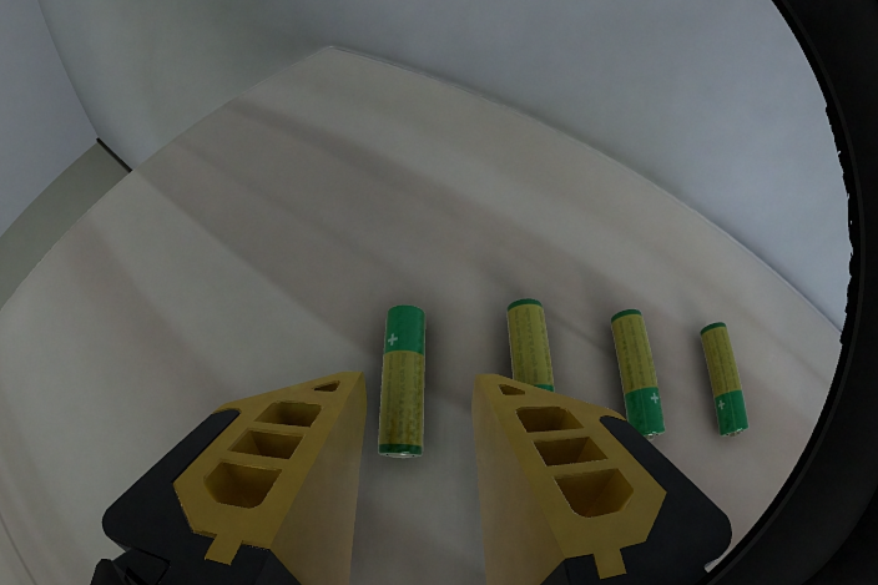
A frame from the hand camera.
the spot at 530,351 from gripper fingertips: 44 mm.
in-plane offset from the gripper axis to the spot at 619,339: Right by 75 mm / down by 12 mm.
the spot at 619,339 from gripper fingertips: 83 mm.
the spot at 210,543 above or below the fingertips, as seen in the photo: Below.
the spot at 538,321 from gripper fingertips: 53 mm.
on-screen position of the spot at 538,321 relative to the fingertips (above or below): Above.
